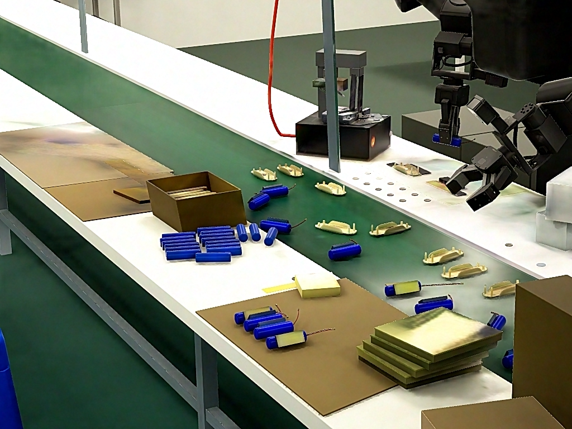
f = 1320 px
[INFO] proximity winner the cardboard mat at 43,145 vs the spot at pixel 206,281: spot at pixel 206,281
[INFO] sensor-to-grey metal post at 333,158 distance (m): 3.15
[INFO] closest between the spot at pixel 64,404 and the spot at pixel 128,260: spot at pixel 128,260
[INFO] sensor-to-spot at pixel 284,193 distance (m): 3.00
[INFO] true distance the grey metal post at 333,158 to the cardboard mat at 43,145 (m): 0.80
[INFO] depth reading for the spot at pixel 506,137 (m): 2.40
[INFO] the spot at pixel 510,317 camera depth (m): 2.28
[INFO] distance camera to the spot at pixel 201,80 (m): 4.23
